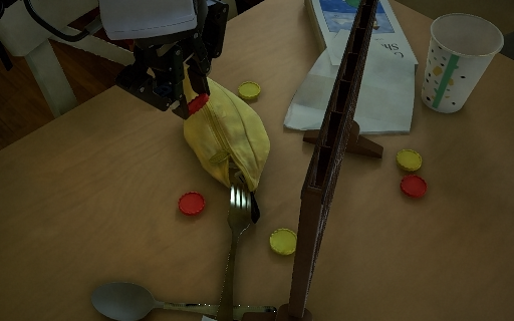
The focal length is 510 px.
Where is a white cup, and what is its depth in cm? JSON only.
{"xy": [457, 63], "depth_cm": 63.5}
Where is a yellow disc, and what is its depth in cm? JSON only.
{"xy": [404, 156], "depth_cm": 65.7}
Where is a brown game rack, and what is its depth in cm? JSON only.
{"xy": [327, 144], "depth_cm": 40.4}
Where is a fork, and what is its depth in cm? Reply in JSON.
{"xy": [239, 224], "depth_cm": 56.7}
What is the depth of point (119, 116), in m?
0.71
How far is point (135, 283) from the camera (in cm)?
55.1
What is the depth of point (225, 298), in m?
0.53
